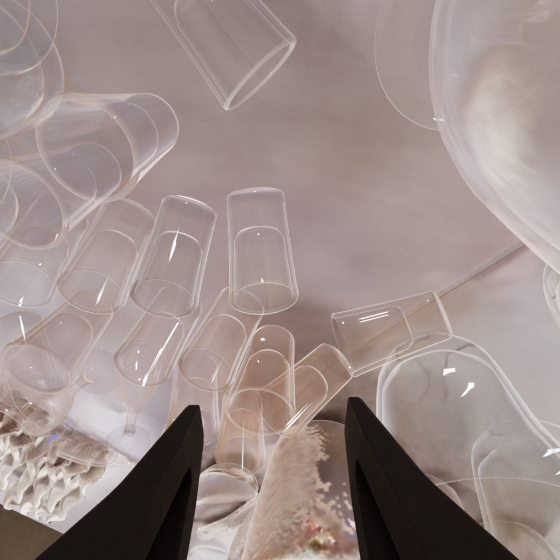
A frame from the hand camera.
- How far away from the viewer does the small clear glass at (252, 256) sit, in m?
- 0.158 meters.
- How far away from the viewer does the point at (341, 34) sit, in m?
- 0.138 meters.
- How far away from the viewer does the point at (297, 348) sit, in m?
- 0.220 meters.
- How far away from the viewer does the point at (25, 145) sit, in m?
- 0.175 meters.
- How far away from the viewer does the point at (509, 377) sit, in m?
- 0.216 meters.
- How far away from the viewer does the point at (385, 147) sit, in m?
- 0.157 meters.
